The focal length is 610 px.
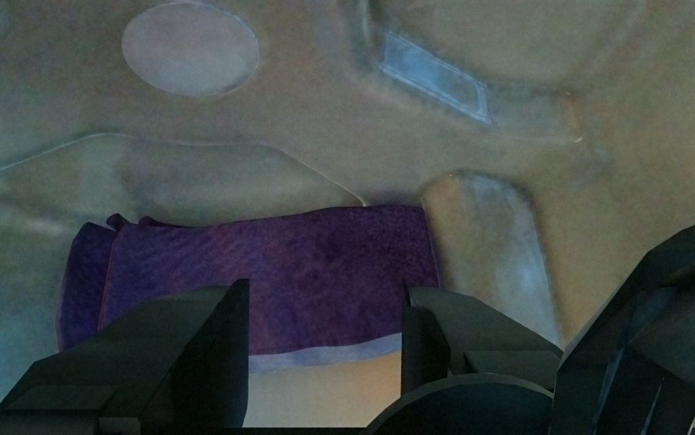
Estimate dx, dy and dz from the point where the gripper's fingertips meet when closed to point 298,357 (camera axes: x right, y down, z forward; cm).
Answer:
(-1.0, 1.5, 5.9)

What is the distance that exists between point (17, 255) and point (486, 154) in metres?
0.154

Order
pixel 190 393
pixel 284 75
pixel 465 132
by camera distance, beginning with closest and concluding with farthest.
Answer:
pixel 190 393
pixel 284 75
pixel 465 132

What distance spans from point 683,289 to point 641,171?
0.473 feet

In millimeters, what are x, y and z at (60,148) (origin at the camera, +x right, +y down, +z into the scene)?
(-85, -20, 181)

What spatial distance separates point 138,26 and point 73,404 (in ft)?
0.277

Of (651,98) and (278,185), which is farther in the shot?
(278,185)

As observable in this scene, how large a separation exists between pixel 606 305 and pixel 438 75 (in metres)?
0.137

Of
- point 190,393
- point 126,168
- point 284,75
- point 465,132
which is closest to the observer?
point 190,393

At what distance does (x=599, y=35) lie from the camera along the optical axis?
6.19 inches

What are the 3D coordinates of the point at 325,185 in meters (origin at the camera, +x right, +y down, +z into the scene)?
(-0.008, -0.011, 0.212)

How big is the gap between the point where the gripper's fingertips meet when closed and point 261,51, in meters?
0.065

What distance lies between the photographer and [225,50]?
130mm

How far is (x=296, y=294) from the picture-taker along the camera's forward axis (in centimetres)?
17.0

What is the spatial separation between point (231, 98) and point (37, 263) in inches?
4.17

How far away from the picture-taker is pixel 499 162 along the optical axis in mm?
178

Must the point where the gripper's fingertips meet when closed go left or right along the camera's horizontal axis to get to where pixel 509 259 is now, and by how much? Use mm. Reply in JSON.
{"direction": "right", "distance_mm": 50}

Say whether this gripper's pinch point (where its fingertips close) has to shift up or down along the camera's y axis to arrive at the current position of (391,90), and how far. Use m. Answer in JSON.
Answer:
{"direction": "up", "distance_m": 0.055}

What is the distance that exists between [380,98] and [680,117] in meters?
0.071

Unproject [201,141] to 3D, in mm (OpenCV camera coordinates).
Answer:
(-38, -20, 158)

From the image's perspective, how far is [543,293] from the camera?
0.572ft

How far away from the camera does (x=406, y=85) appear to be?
0.488 feet

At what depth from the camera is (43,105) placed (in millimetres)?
141

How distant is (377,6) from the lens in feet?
0.470

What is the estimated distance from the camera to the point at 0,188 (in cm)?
19.5

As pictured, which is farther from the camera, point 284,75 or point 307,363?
point 307,363

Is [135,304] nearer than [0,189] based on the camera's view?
Yes
